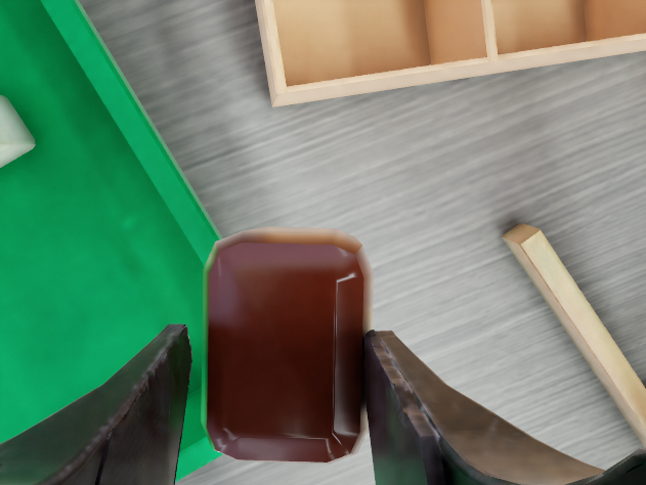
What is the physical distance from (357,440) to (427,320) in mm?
216

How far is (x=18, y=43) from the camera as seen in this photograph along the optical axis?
31.5cm

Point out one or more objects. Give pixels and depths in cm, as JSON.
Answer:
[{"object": "dark reddish-brown block", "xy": [308, 379], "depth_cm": 14.3}, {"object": "wooden clothes rack", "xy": [617, 366], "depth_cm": 34.5}]

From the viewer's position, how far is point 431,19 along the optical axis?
318 mm

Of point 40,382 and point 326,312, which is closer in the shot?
point 326,312

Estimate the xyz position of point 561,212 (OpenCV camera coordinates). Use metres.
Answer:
(0.126, -0.016, 0.357)

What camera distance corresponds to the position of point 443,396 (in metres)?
0.104

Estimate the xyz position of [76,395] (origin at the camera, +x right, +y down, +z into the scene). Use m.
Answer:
(-0.125, 0.077, 0.342)

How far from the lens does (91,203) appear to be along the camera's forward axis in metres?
0.329

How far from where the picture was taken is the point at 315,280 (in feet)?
0.468

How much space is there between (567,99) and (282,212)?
6.21 inches

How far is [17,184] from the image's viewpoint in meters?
0.324

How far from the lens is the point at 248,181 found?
0.337 m

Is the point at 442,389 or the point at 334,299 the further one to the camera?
the point at 334,299

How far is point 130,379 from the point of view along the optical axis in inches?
4.32

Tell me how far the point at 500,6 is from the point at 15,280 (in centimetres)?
27.1

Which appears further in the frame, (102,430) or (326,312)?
(326,312)
